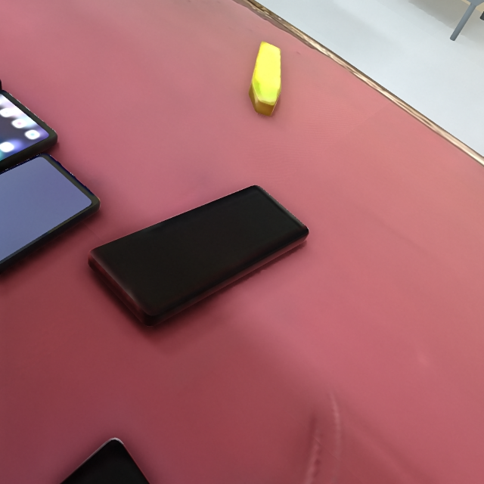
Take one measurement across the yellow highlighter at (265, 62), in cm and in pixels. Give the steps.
True size ≈ 2.9 cm
Edge pixels: (255, 61), (281, 65)
Apparent size = √((281 − 255)² + (65 − 61)²) = 26 px
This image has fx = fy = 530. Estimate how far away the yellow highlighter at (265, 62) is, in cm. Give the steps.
Distance from the camera = focal length × true size / apparent size = 530 × 2.9 / 26 = 59.1 cm
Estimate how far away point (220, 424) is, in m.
0.337
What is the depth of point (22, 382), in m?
0.322
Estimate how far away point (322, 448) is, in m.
0.344
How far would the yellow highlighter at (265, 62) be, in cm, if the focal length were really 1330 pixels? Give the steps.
Distance from the camera = focal length × true size / apparent size = 1330 × 2.9 / 26 = 148.3 cm
